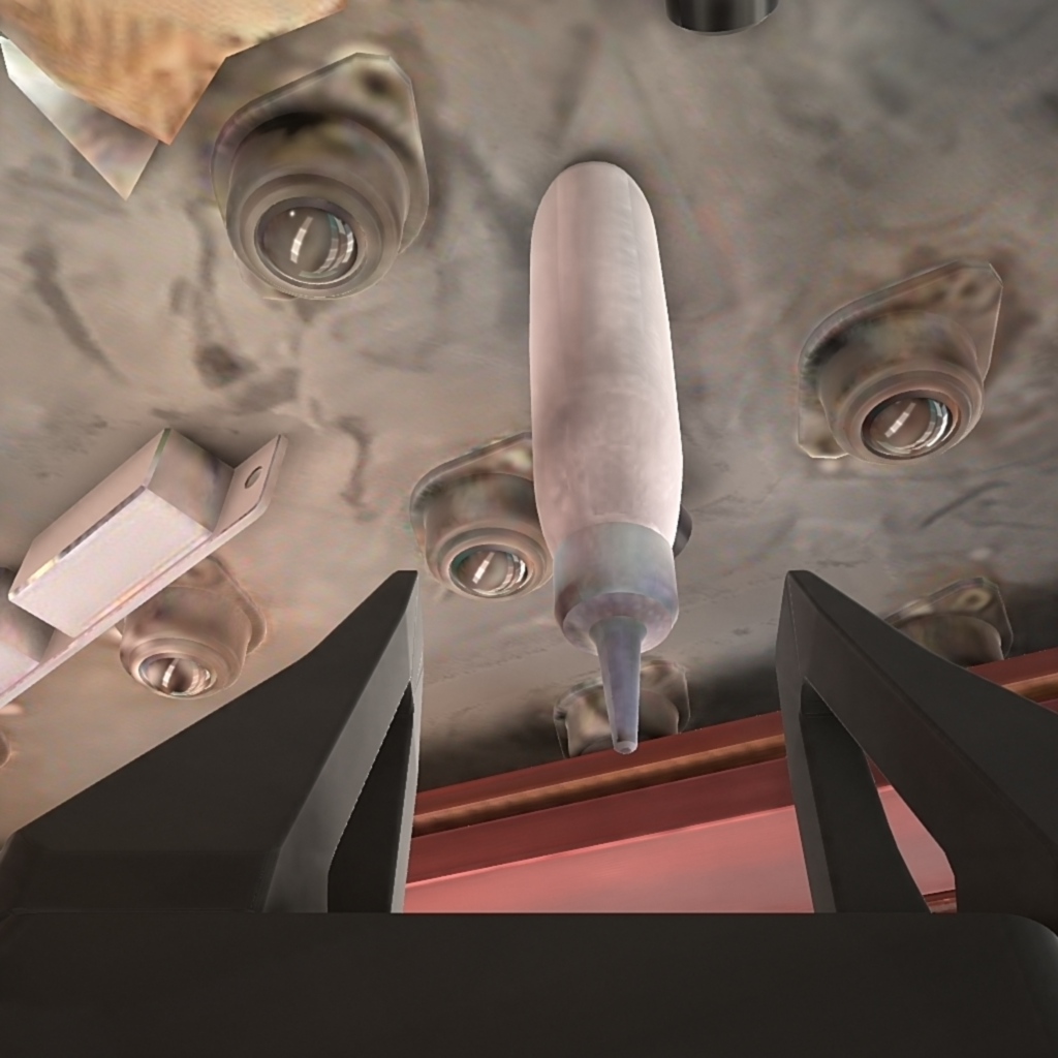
Distance of the whitish metal strip from the lens?
Answer:
231 mm
open gripper how much for the white glue bottle?
Answer:
19 mm
What is the direct line distance between the white glue bottle at (630, 579) and the whitish metal strip at (116, 559)?
Answer:
118 mm
